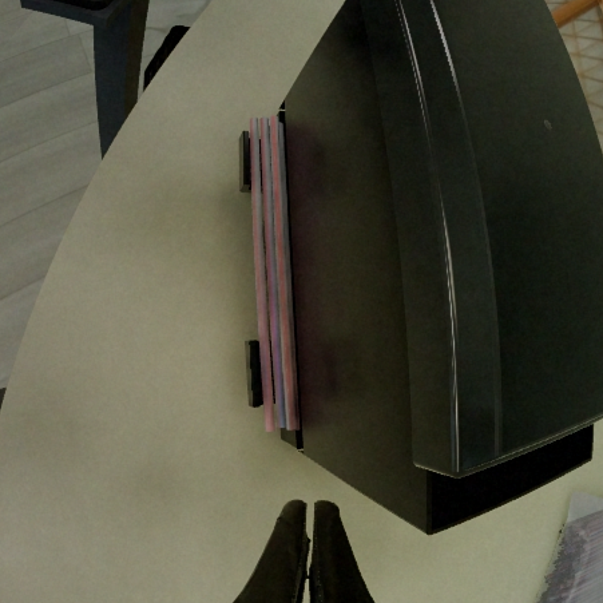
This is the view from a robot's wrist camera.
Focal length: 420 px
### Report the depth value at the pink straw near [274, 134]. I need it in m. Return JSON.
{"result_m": 0.245}

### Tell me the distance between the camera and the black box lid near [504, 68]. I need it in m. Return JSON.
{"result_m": 0.122}

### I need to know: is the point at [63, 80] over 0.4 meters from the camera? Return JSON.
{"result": true}

